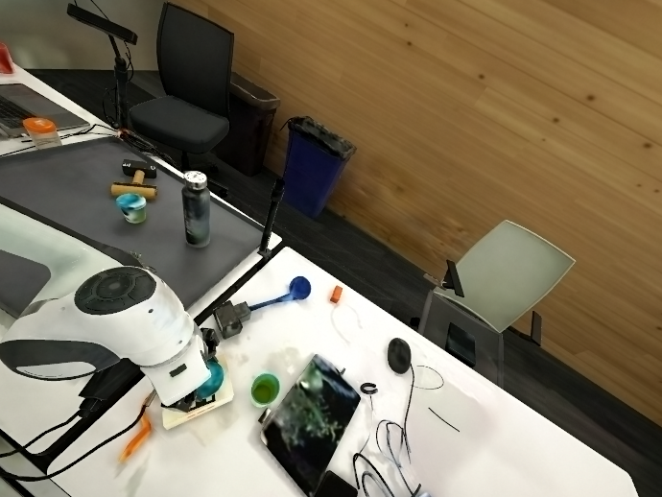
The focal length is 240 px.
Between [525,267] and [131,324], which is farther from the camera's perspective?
[525,267]

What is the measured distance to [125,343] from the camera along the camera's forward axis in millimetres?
301

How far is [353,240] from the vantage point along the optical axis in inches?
92.55

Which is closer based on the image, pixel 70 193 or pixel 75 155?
pixel 70 193

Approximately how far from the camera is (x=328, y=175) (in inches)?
77.26

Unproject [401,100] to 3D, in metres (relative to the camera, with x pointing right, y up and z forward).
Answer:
(0.534, 1.106, 1.719)

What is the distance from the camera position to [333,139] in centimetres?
201.4

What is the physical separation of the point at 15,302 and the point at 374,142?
2048mm

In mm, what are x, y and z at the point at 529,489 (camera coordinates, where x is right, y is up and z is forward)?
(590, -711, 696)

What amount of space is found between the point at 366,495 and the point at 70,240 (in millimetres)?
762

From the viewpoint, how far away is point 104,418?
52.1 centimetres

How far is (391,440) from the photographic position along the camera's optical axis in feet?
2.18

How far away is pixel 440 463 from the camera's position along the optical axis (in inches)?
26.20

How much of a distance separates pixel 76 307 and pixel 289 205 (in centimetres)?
215.1

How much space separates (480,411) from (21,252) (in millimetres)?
1166

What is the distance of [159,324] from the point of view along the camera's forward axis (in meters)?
0.32
